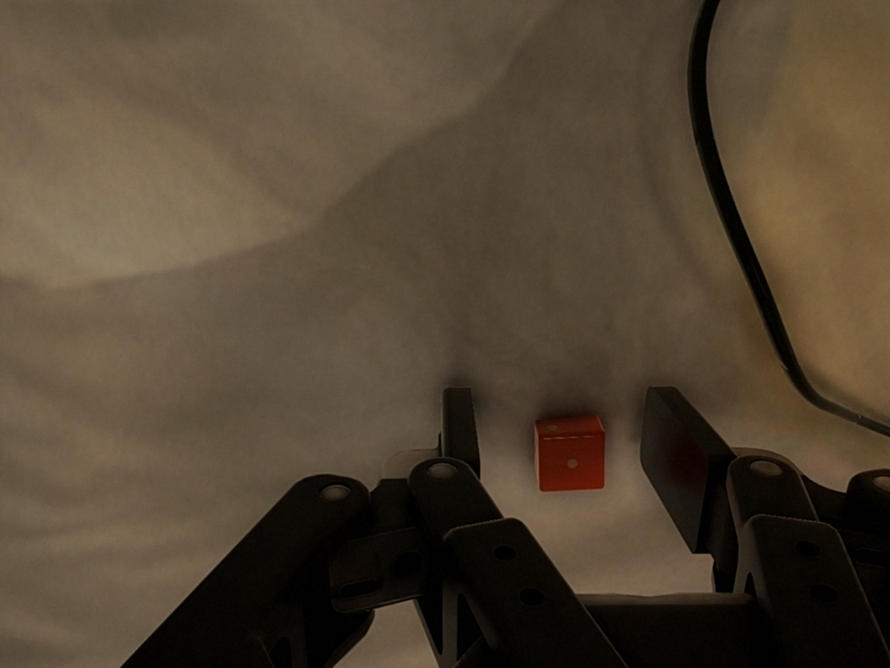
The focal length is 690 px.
How far off are the gripper fingertips from pixel [471, 37], in cm? Tell me briefly.
Something like 9 centimetres.
Moving forward 4 centimetres along where it's aimed, does the hand stay short of pixel [774, 192]? Answer yes or no.
no
Give the vertical distance between the gripper's pointing direction and pixel [774, 192] in the hand-mounted camera view. In cm, please. Tell me briefly.
Moving 5 centimetres up aligns it.
